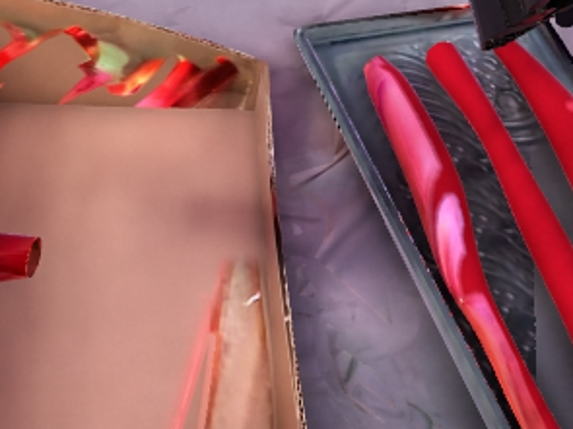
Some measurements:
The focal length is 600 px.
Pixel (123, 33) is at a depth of 32.7 cm.
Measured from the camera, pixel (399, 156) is 38.4 cm away.
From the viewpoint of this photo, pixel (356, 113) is 40.5 cm away.
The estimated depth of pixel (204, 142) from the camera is 37.8 cm.
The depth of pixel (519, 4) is 27.7 cm.
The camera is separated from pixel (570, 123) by 40.8 cm.
